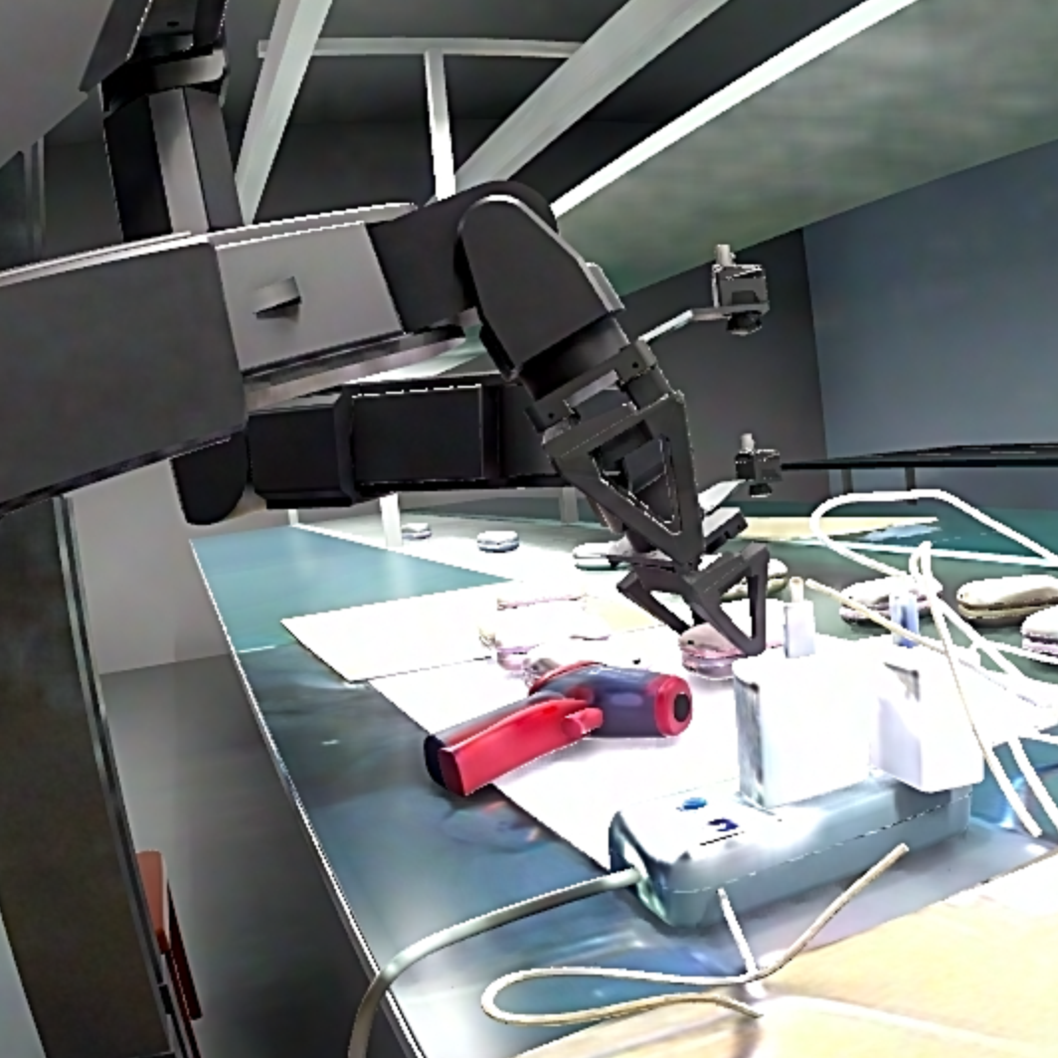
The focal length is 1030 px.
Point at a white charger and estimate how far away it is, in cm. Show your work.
Location: (782, 750)
Endpoints: (793, 578), (806, 799)
Span in pixels = √((806 - 793)² + (799 - 578)²) = 221 px
Actual span ≈ 8.7 cm
Distance from the camera = focal length · actual span / span in pixels = 1030 · 8.7 / 221 = 40.5 cm
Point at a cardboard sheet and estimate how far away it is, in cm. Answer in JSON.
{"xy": [438, 621], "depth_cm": 115.4}
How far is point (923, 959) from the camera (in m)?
0.289
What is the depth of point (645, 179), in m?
1.076
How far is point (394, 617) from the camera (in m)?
1.222
